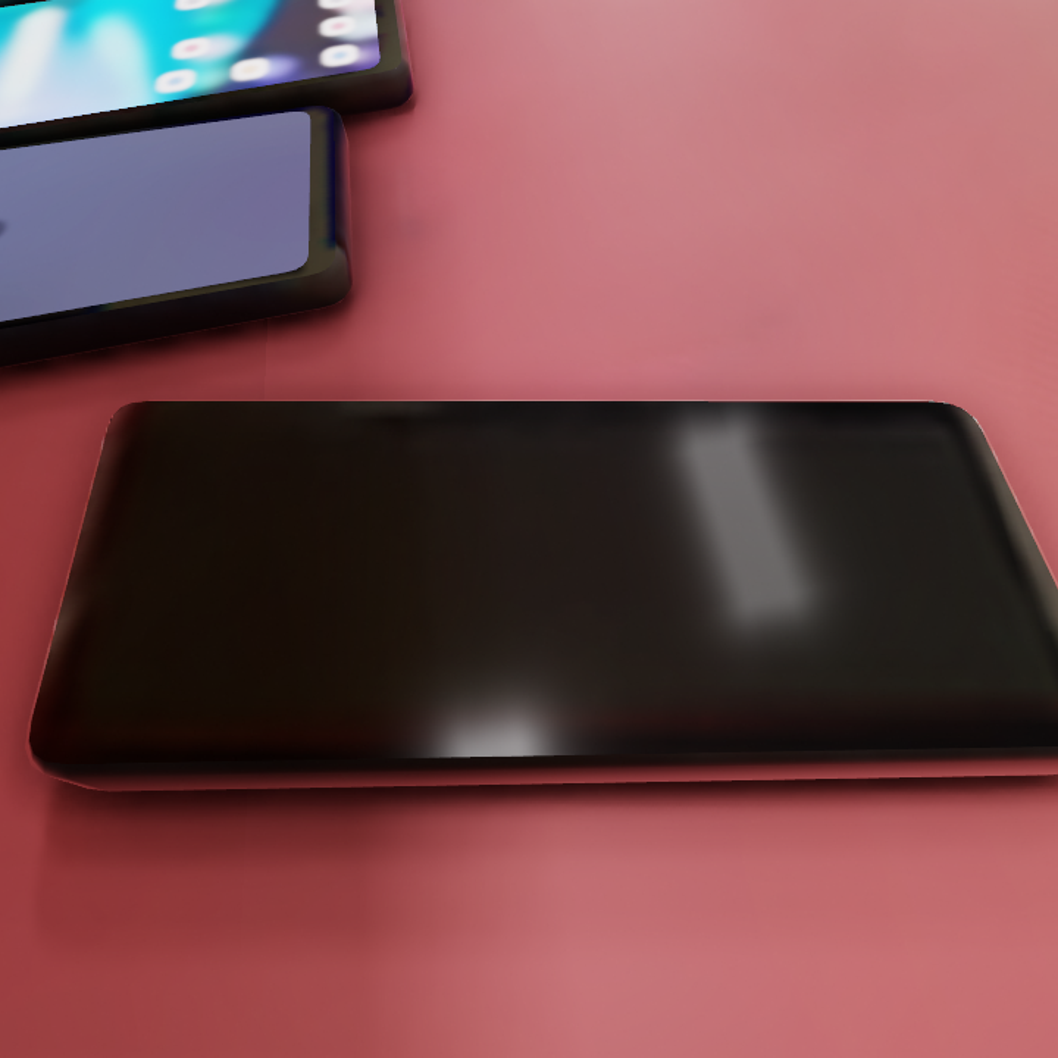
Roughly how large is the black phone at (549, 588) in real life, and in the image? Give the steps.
True size ≈ 16.0 cm
Edge pixels: (62, 597), (1056, 579)
Size in the image = sqrt((1056 - 62)^2 + (597 - 579)^2) = 994 px
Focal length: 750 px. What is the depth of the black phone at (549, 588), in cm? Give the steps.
Distance = focal length * true size / size in the image = 750 * 16.0 / 994 = 12.1 cm
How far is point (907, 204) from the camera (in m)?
0.19
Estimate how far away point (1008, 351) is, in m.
0.16
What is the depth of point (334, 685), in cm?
11.3
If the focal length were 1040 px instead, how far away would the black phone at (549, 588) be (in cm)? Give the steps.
Distance = focal length * true size / size in the image = 1040 * 16.0 / 994 = 16.7 cm
